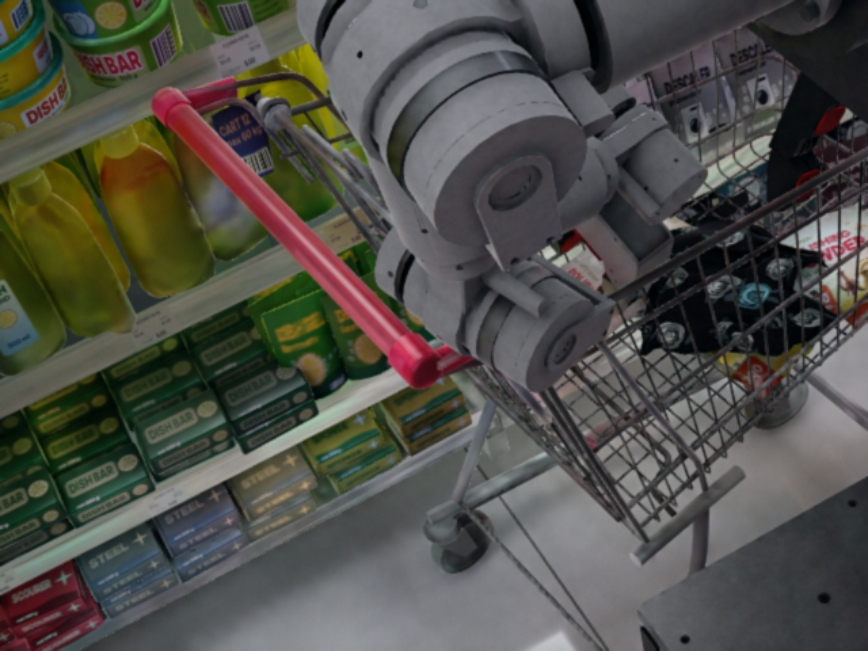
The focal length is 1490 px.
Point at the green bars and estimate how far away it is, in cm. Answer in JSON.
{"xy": [193, 436], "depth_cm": 177.3}
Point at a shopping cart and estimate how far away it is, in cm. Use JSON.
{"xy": [421, 366], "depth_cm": 111.7}
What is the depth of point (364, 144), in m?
0.733
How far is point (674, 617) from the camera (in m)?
1.524
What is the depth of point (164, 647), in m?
2.114
